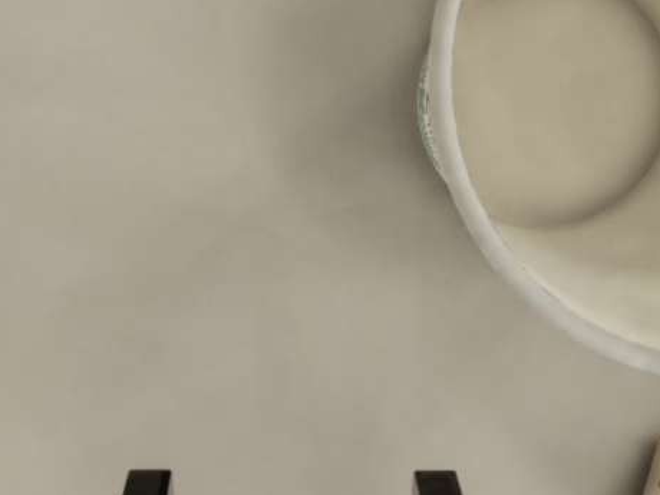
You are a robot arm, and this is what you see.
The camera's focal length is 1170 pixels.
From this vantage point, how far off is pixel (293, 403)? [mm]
285mm
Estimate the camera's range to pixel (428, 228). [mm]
284mm
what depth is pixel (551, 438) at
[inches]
11.4in
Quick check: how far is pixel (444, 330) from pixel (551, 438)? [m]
0.039m
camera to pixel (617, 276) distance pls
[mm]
226mm
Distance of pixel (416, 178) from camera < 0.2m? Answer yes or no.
no
